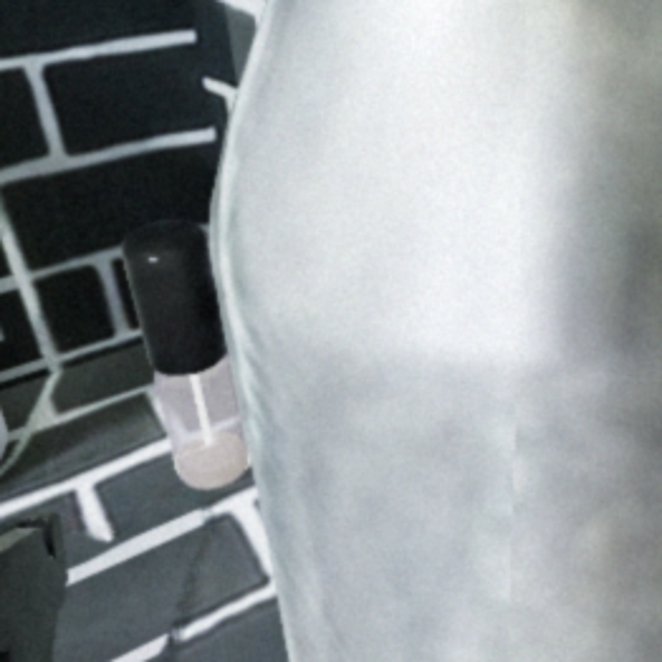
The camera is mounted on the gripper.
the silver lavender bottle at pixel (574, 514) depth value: 6.2 cm
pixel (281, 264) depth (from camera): 6.3 cm
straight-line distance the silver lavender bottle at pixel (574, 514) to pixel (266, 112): 4.0 cm
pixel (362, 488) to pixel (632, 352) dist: 2.5 cm
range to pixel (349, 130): 5.7 cm
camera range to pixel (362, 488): 6.8 cm
